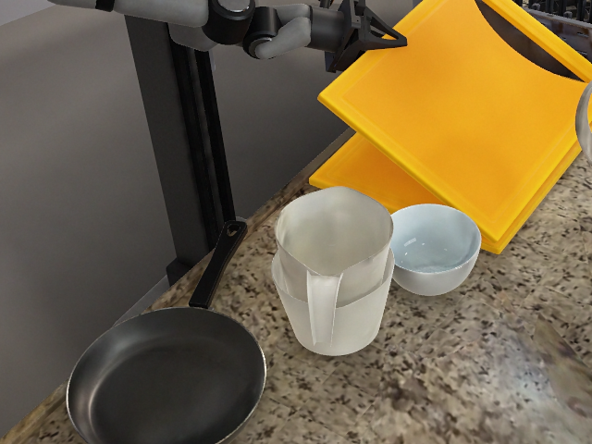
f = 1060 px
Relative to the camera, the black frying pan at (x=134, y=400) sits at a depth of 1.24 meters.
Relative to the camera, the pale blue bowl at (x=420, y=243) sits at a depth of 1.37 meters.
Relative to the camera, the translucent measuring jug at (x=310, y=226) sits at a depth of 1.27 meters.
